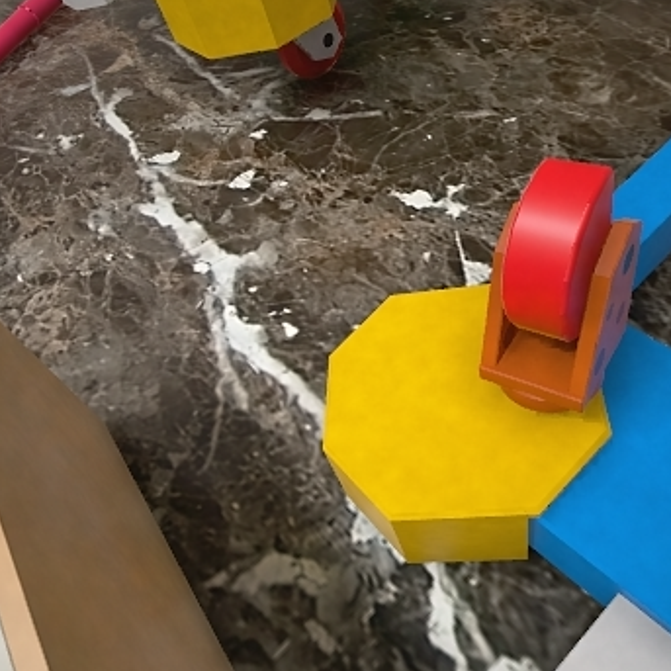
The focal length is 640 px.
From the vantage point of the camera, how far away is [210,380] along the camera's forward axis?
16.9cm

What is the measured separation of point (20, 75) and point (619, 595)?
0.334 meters

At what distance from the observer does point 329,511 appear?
13.8cm

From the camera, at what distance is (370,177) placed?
0.206 metres

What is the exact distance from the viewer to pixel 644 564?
0.098 m

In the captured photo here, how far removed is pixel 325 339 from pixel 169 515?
0.058 metres

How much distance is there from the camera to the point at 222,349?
0.175 metres

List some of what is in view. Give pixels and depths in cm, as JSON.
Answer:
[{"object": "yellow octagonal block", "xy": [441, 486], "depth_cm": 11.0}, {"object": "rusty caster", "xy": [558, 272], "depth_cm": 9.2}]

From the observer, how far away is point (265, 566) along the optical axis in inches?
5.29

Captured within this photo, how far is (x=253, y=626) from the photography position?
0.417 ft

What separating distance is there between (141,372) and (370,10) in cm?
18.8

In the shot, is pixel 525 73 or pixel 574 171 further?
pixel 525 73

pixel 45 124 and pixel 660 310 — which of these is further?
pixel 45 124

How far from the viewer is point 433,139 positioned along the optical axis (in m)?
0.210

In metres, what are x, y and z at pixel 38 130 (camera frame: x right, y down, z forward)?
(-0.125, -0.086, 0.276)

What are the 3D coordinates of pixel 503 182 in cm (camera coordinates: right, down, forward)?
(5.0, -4.5, 19.0)

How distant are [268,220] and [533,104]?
9.4 centimetres

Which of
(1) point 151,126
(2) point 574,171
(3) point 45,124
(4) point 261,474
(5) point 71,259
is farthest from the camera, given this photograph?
(3) point 45,124
